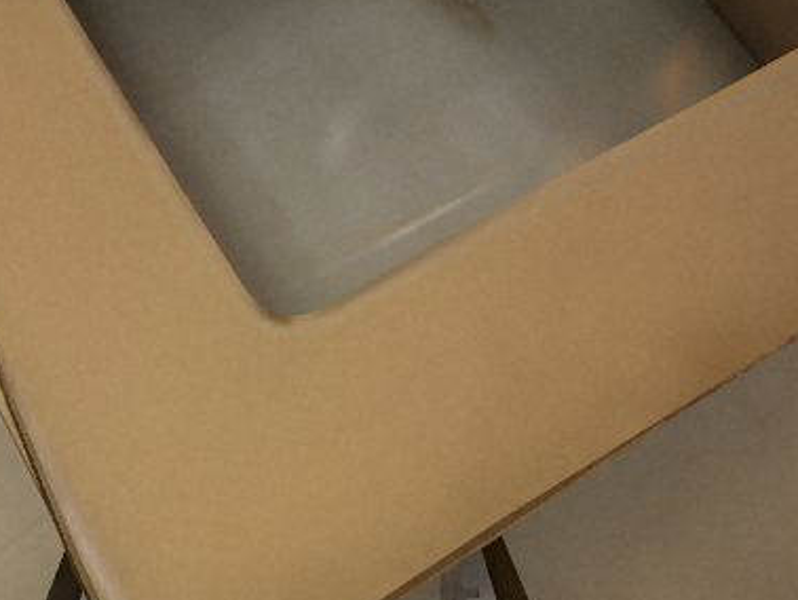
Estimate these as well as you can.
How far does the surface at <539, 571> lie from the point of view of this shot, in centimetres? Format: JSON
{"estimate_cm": 20}
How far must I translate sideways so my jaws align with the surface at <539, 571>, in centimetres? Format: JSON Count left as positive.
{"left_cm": -6}
